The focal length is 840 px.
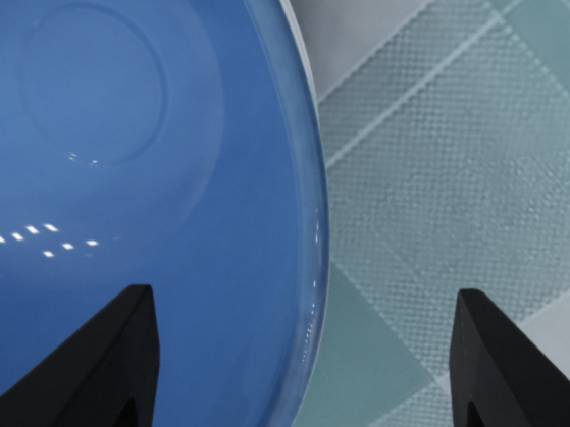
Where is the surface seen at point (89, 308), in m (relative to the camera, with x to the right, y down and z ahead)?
(-0.050, 0.024, 0.223)

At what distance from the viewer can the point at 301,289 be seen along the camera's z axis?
0.399 ft

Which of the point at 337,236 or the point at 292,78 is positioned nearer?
the point at 292,78

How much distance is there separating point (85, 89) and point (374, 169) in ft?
0.25

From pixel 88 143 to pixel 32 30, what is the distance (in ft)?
0.10

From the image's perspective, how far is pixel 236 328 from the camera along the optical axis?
187 millimetres

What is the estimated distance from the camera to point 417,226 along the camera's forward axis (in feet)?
0.68

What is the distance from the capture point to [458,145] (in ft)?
0.65

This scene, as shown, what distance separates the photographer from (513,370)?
8.7 centimetres

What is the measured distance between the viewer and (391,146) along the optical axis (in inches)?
8.01

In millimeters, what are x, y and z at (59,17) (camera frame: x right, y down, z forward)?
(-56, -49, 213)

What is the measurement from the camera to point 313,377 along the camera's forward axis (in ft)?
0.77

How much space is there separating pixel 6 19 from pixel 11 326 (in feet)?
0.26

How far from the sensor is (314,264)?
119 mm

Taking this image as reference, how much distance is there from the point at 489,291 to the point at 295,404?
0.310 feet

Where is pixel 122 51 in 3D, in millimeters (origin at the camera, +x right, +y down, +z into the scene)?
(-40, -40, 210)

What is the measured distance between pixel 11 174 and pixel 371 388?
0.11m

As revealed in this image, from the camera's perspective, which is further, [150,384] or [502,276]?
[502,276]

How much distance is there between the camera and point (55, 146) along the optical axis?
226 mm
